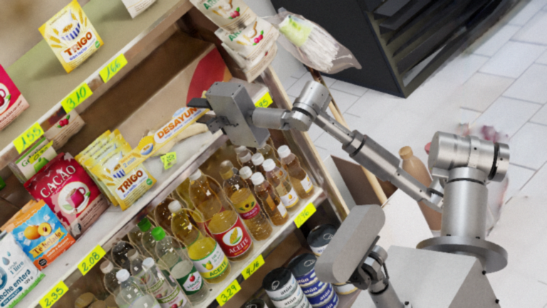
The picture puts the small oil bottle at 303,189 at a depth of 308 centimeters.
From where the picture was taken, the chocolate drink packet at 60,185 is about 275 centimeters away.
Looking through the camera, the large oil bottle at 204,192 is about 289 centimeters away.
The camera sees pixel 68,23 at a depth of 263 centimeters.
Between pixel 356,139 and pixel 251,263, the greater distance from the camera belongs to pixel 251,263.
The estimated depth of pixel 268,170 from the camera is 301 centimeters.
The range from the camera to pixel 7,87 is 257 centimeters.
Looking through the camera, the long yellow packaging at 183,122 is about 271 centimeters away.
